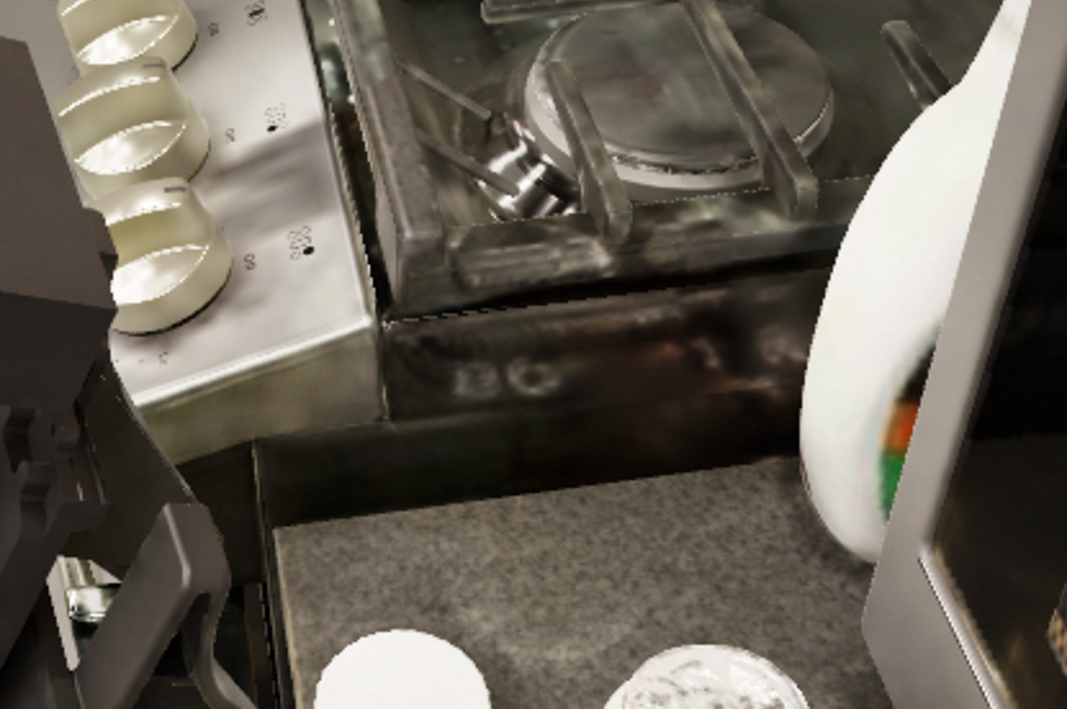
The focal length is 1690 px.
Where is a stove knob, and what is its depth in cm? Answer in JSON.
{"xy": [122, 150], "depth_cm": 59.2}
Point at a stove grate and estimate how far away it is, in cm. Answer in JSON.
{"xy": [690, 229], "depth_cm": 52.8}
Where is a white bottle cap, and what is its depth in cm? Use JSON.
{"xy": [402, 707], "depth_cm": 48.5}
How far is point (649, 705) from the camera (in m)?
0.38
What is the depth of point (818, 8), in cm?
72.0
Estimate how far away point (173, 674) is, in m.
0.35
